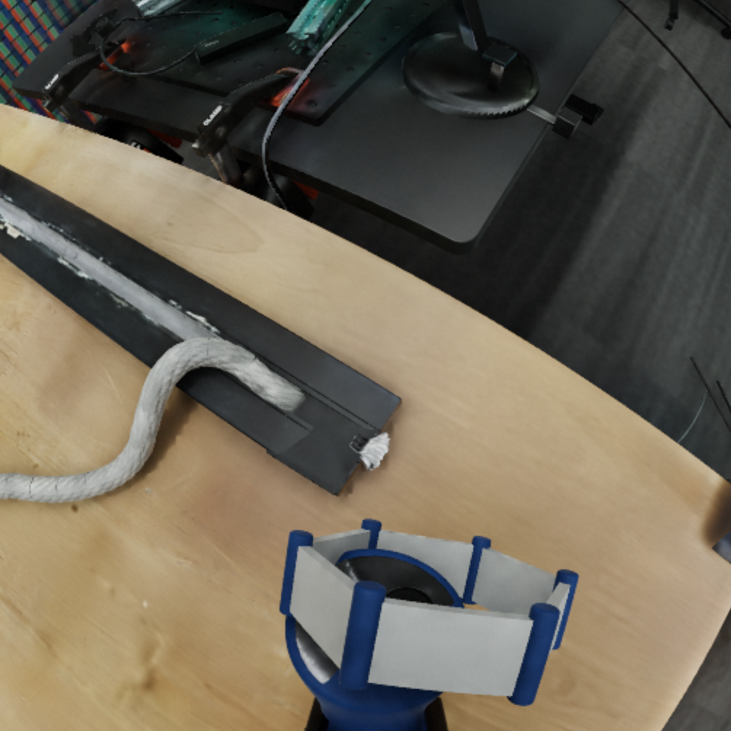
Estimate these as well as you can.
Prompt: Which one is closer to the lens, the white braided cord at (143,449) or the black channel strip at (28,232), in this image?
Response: the white braided cord

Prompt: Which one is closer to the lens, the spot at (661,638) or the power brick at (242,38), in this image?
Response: the spot at (661,638)

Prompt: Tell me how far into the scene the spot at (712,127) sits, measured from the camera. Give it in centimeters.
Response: Its depth is about 126.6 centimeters.

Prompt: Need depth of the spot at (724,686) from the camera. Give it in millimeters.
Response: I'd estimate 801 millimeters.

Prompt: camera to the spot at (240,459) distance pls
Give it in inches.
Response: Close to 11.7 inches.

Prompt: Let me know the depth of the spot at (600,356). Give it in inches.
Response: The spot at (600,356) sits about 41.5 inches away.

